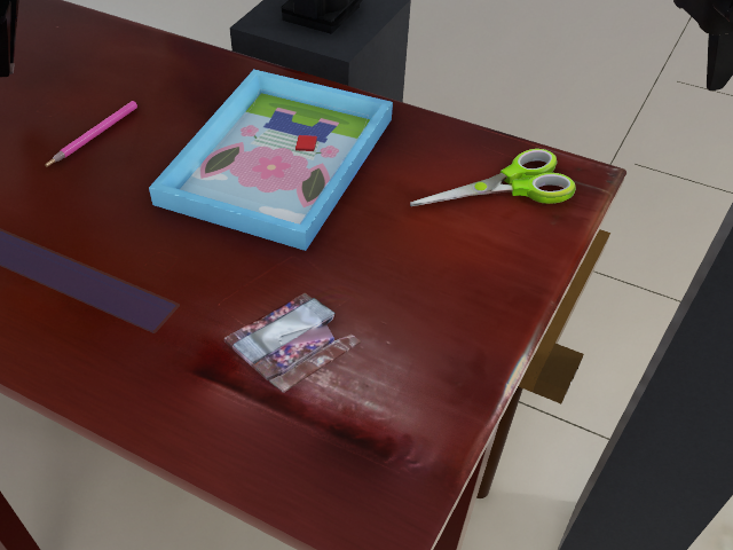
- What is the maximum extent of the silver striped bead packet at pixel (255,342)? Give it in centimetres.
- Physically, the silver striped bead packet at pixel (255,342) is about 7.3 cm in length.
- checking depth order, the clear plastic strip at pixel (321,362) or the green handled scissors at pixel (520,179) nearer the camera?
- From the camera's viewpoint, the closer of the clear plastic strip at pixel (321,362) and the green handled scissors at pixel (520,179) is the clear plastic strip.
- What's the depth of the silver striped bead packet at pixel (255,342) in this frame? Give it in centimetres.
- In camera coordinates, the silver striped bead packet at pixel (255,342) has a depth of 53.5 cm.
